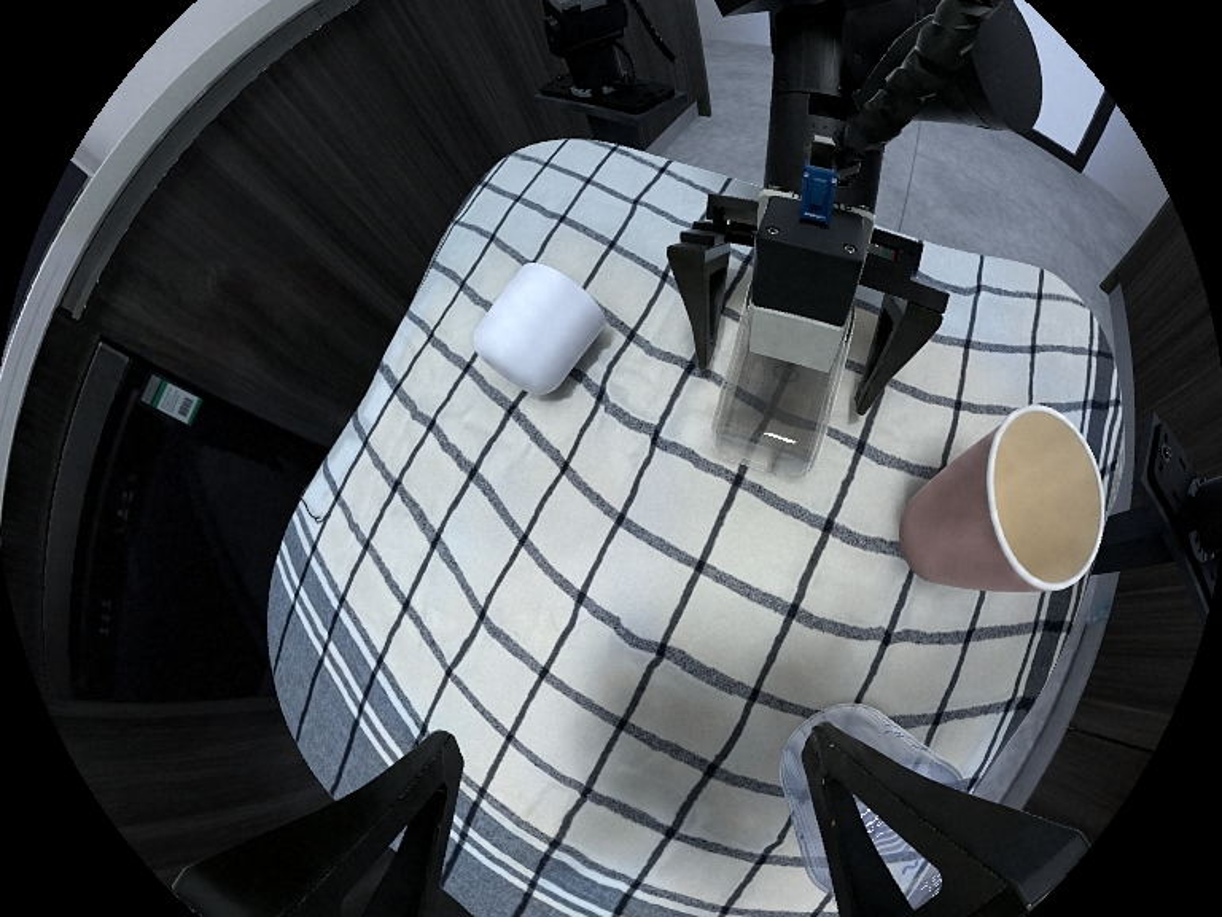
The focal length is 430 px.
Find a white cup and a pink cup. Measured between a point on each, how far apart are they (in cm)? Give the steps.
White cup: at (521, 331), depth ≈ 23.2 cm
Pink cup: at (969, 551), depth ≈ 12.5 cm
Gap across the image ≈ 22.3 cm
Depth gap = 23.2 - 12.5 = 10.7 cm
Straight-line distance = √(gap across the image² + depth gap²) = √(22.3² + 10.7²) = 24.7 cm
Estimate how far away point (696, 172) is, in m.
0.306
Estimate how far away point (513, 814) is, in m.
0.207
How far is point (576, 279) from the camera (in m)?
0.316
